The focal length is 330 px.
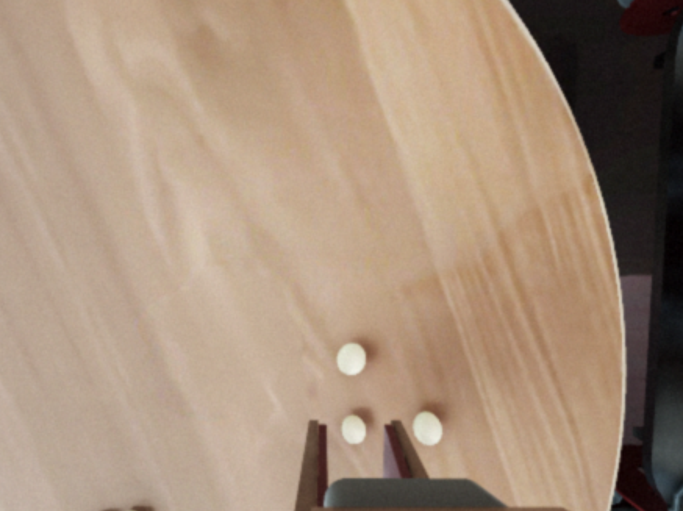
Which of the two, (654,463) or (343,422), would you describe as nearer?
(343,422)

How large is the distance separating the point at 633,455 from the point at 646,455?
0.17 metres

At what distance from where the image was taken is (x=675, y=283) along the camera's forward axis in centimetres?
33.4

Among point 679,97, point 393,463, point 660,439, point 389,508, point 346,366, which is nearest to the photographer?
point 389,508

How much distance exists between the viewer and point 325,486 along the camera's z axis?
91 millimetres

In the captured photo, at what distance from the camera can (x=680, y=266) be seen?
0.33 metres

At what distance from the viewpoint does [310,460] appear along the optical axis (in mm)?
100

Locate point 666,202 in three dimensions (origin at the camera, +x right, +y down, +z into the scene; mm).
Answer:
(301, -50, 326)

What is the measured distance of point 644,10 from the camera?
39.4 centimetres

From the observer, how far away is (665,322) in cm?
33.7

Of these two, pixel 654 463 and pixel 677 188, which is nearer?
pixel 677 188

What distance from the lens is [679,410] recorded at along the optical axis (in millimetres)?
347

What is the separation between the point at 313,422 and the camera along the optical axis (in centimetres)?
11.9

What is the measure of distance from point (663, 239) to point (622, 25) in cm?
28.5

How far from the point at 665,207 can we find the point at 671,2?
0.25 m

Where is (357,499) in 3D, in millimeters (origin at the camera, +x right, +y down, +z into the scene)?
(2, 31, 41)

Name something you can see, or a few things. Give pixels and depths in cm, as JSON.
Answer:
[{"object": "cream rounded ball", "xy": [422, 422], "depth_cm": 15.4}]

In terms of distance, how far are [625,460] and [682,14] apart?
1.732 ft
